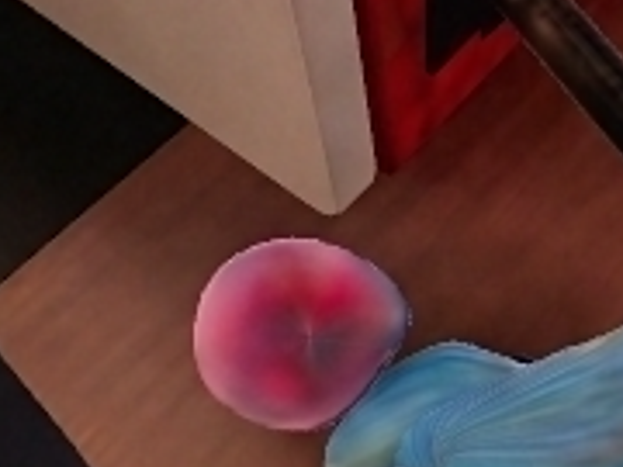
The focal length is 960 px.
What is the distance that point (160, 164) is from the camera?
0.170 m

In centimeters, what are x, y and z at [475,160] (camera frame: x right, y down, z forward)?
(2.8, -1.2, 16.2)

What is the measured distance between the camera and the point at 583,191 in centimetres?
15.6

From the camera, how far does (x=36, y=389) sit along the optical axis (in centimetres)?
15.2

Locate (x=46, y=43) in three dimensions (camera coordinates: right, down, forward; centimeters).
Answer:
(-4.6, -3.4, 18.6)

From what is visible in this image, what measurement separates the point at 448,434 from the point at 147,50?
86 mm

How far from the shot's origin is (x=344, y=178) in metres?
0.148

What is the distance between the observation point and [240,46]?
13.3 cm

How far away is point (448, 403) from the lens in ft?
0.363

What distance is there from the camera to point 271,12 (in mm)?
118

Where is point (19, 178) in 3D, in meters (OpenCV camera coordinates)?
(-0.047, -0.009, 0.172)

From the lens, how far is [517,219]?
155 millimetres

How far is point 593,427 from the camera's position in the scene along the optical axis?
0.302 feet

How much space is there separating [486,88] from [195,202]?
0.054m
